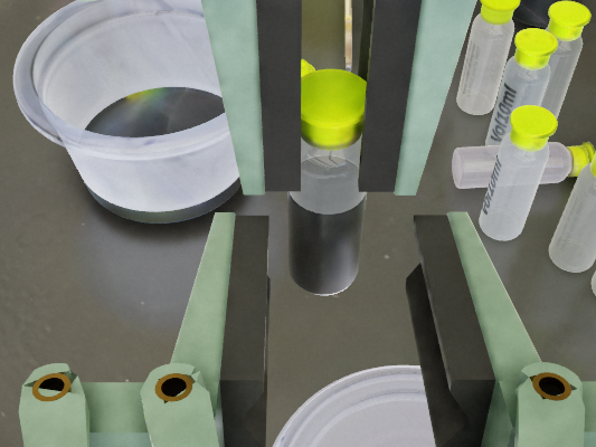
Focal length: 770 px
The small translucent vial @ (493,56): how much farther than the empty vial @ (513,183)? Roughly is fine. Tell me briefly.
Close to 5 cm.

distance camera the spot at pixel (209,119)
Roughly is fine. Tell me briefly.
Estimated at 35 cm.

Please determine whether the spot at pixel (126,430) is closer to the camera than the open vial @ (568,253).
yes

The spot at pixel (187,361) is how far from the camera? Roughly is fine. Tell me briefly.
The camera is 13 cm from the spot at pixel (187,361).

